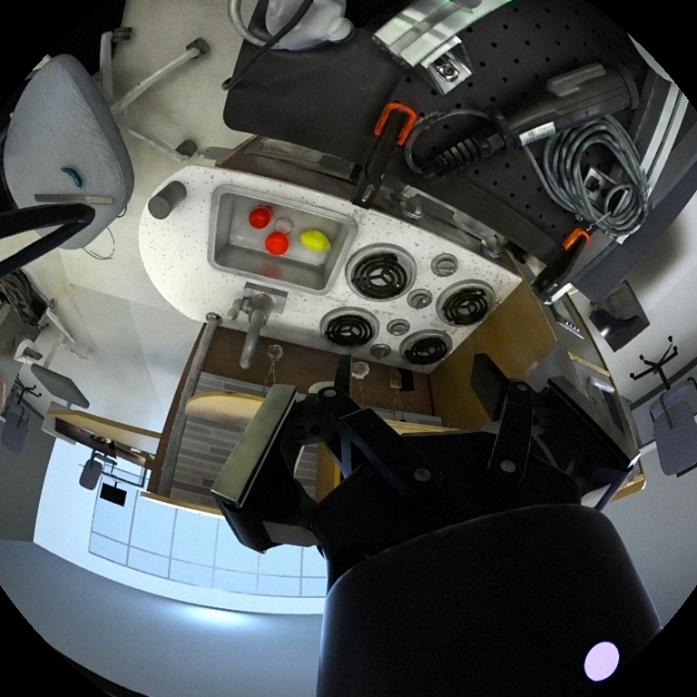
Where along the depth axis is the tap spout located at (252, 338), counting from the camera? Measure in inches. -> 16.4 inches
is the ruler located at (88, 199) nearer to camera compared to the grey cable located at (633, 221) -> no
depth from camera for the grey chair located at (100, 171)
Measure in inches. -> 14.8 inches
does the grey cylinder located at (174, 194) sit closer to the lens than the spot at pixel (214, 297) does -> yes
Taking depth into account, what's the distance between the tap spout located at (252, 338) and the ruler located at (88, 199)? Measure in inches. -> 22.7 inches
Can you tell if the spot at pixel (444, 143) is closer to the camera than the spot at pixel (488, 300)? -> yes
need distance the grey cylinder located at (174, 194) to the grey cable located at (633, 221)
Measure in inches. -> 24.3 inches
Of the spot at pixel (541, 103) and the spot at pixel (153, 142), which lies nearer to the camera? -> the spot at pixel (541, 103)
